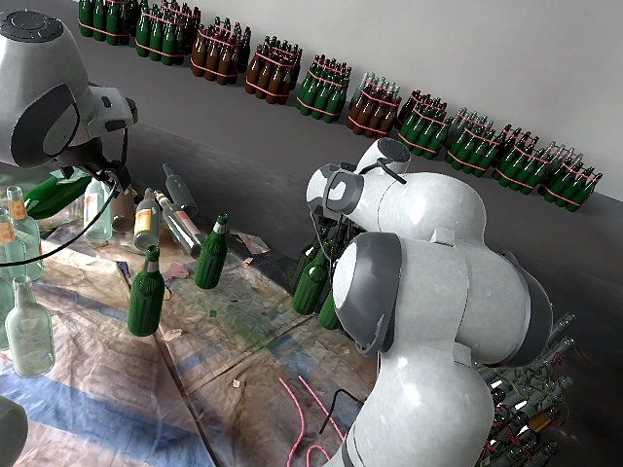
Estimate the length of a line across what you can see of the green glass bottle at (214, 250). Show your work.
Actual size ~ 6.9 cm
Opposite edges: (201, 247), (226, 254)
Size in the image = sqrt((226 - 201)**2 + (254 - 247)**2) = 26 px
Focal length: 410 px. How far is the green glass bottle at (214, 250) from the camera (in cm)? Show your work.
Depth = focal length * actual size / size in the image = 410 * 6.9 / 26 = 108.8 cm
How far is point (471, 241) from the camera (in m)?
0.432
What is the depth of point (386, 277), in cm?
36.3
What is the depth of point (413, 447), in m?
0.337
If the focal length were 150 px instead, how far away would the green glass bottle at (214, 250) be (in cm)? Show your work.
Depth = focal length * actual size / size in the image = 150 * 6.9 / 26 = 39.8 cm
